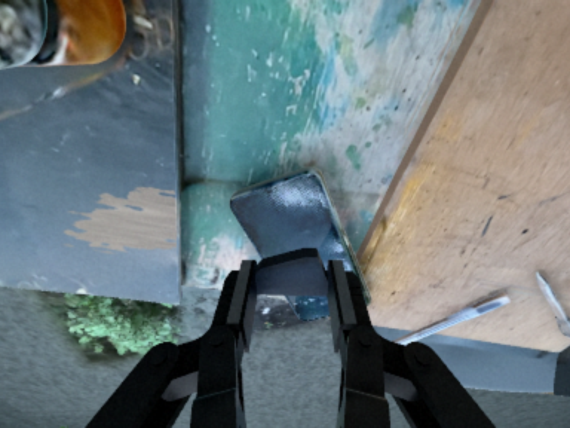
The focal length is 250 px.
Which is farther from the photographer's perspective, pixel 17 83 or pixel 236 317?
pixel 17 83

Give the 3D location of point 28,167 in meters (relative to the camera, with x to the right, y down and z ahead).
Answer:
(-0.181, -0.033, 0.188)

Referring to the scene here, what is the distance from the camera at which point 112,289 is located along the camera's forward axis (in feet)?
0.831

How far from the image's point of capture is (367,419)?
0.221 ft

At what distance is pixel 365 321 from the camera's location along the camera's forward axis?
0.102 m

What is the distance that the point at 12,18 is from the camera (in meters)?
0.084

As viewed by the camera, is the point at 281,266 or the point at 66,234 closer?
the point at 281,266

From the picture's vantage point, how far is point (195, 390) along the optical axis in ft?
0.311

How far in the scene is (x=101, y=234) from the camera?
219 millimetres

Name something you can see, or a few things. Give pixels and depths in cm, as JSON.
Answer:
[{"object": "silver pen", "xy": [447, 323], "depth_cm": 27.2}, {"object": "silver-grey pen", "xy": [569, 327], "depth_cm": 26.6}, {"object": "small dark angular block", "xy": [305, 268], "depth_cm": 12.3}]

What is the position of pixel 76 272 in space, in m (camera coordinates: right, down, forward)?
(-0.191, 0.055, 0.242)

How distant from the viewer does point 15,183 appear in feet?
0.639

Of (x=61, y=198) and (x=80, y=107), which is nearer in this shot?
(x=80, y=107)

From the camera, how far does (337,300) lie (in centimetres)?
10.6

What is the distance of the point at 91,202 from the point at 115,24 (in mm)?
130

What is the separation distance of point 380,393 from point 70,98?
22.3cm

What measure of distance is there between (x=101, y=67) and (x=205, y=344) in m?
0.167

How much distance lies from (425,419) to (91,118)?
0.768ft
